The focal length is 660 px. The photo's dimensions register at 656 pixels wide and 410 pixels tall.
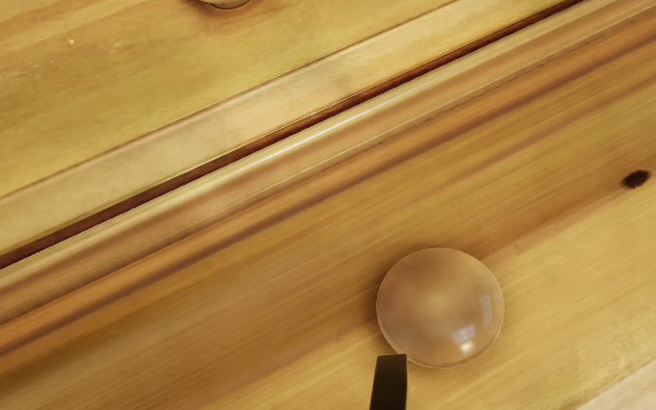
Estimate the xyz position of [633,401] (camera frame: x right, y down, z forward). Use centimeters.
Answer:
(10.9, 7.0, 23.0)

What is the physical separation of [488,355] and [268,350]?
0.083m

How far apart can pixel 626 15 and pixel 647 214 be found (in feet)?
0.413

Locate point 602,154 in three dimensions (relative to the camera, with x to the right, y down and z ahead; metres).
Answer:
(0.121, -0.022, 0.284)

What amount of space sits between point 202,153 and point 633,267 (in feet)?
0.631

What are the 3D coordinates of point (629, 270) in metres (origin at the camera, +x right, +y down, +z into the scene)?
(0.119, 0.026, 0.253)

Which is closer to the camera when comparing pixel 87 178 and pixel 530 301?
pixel 530 301

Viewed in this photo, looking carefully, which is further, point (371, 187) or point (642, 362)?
point (371, 187)

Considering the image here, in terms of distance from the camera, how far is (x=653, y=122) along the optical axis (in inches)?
11.38

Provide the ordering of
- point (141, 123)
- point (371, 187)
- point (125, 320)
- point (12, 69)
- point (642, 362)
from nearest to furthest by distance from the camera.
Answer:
1. point (642, 362)
2. point (125, 320)
3. point (371, 187)
4. point (141, 123)
5. point (12, 69)

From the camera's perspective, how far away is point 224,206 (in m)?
0.302

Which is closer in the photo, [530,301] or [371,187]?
[530,301]

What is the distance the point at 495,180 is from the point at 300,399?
123mm

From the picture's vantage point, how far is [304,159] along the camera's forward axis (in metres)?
0.302

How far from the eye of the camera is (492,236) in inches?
10.62

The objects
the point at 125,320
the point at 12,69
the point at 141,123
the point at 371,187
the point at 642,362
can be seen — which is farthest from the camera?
the point at 12,69

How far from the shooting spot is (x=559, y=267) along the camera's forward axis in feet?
0.846

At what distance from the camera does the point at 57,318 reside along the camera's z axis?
28.3 cm

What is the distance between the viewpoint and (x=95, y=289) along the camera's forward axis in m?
0.290

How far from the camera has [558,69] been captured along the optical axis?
12.61 inches

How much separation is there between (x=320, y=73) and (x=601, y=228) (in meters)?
0.149

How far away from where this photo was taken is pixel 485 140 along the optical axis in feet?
0.972
